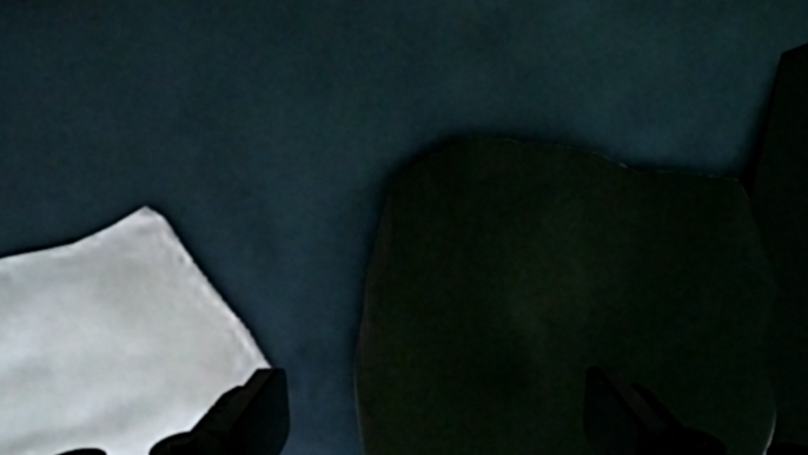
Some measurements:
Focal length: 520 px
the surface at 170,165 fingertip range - 125 millimeters
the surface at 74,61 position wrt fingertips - 124 millimeters left, 98 millimeters up, 53 millimeters forward
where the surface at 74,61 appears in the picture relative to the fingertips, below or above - above
